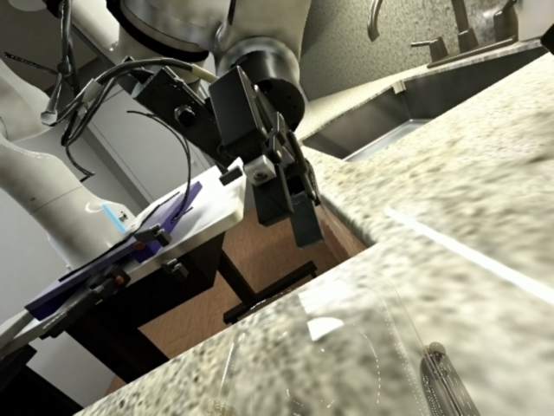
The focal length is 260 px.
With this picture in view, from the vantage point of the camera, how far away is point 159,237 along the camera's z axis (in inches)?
17.57

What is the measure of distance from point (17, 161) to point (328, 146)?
2.665ft

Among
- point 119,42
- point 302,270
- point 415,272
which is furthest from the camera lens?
point 302,270

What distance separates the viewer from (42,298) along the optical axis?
532 millimetres

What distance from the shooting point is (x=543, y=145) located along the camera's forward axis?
0.22 meters

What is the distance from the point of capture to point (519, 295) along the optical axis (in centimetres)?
13.5

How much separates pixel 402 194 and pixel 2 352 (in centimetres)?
83.7

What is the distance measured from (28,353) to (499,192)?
1750 millimetres

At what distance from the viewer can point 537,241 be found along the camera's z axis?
0.507ft

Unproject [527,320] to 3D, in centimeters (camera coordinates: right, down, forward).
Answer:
(12.1, 5.4, 12.4)

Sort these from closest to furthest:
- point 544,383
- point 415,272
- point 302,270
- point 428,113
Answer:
point 544,383
point 415,272
point 428,113
point 302,270

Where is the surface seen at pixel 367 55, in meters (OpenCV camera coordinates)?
(0.403, -0.680, 1.144)

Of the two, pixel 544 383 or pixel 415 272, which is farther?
pixel 415 272

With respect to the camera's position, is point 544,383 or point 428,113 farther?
point 428,113

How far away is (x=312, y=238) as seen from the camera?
0.20 metres

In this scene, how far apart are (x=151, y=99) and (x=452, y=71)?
75.4 cm

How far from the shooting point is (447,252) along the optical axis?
18.1 centimetres

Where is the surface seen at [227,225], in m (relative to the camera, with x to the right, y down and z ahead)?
(-0.097, 0.035, 0.502)

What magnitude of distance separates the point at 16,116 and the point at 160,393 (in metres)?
0.60

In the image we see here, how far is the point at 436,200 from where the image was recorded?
235mm

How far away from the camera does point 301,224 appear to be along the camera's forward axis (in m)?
0.21

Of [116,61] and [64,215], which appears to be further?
[64,215]

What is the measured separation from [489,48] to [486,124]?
1.415 feet
